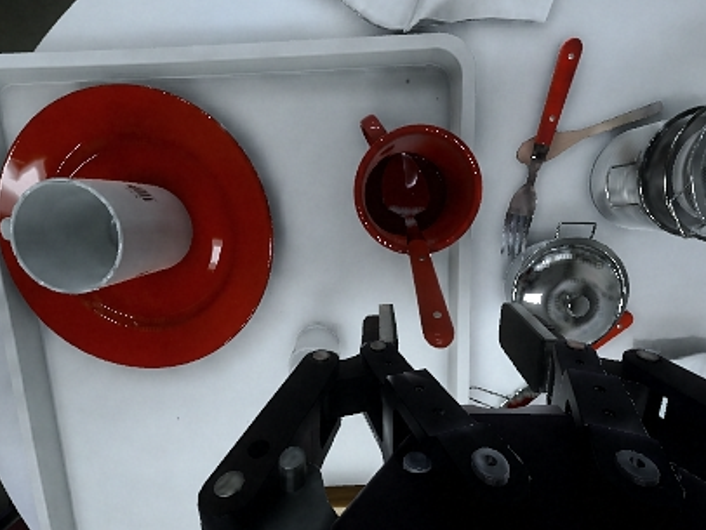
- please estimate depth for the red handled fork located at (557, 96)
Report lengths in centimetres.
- Estimated at 30.0 cm.
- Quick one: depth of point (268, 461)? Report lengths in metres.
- About 0.075 m from the camera.
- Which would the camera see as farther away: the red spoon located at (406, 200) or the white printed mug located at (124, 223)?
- That would be the red spoon.
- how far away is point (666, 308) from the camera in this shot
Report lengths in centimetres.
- Close to 34.0 cm.
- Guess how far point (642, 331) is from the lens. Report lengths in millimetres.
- That's 345 mm.
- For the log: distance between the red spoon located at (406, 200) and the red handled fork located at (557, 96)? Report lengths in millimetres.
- approx 156 mm
